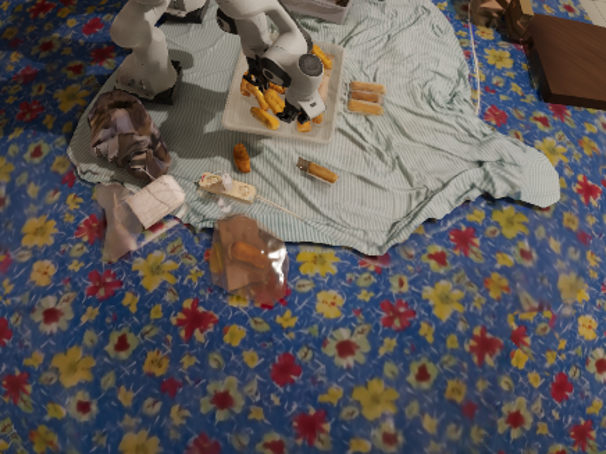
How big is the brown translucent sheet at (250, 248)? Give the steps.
Real span: about 25.1 cm
Endpoints: (245, 298), (254, 218)
Span in pixels = sqrt((254 - 245)^2 + (298 - 218)^2) = 81 px
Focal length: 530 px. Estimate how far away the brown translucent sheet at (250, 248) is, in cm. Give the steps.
Distance from the camera = focal length * real span / span in pixels = 530 * 25.1 / 81 = 164.2 cm
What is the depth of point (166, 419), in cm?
147.3
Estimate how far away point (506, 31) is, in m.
1.994
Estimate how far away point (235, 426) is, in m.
1.479
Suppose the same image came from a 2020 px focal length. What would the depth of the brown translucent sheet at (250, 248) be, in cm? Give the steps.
Distance from the camera = focal length * real span / span in pixels = 2020 * 25.1 / 81 = 626.0 cm
